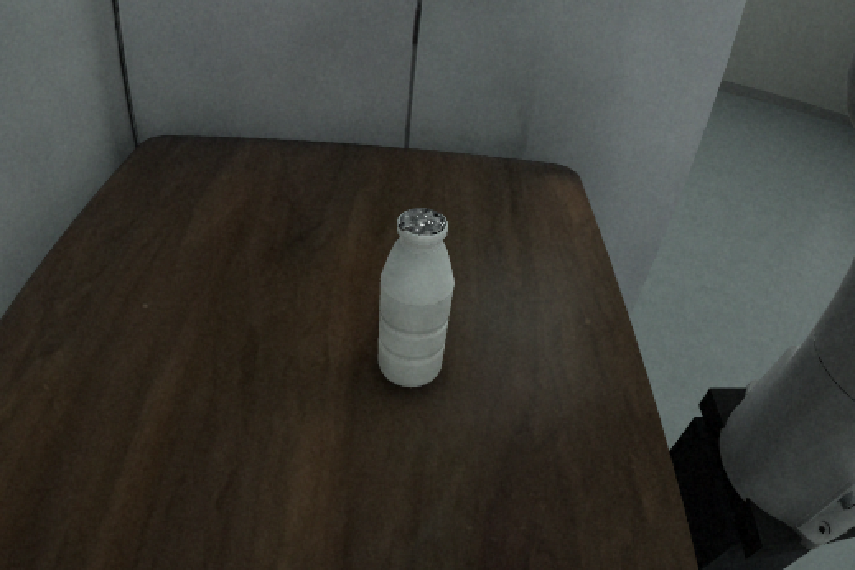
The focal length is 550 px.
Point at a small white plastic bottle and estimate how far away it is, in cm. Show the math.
Position in the image: (420, 241)
Endpoints: (380, 295), (451, 299)
Span in the image = sqrt((451 - 380)^2 + (299 - 295)^2) = 71 px
Actual span: about 4.6 cm
Distance = focal length * actual span / span in the image = 550 * 4.6 / 71 = 35.6 cm
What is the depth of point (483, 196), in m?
0.625
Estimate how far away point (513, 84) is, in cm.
64.2
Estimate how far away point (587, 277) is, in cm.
53.3
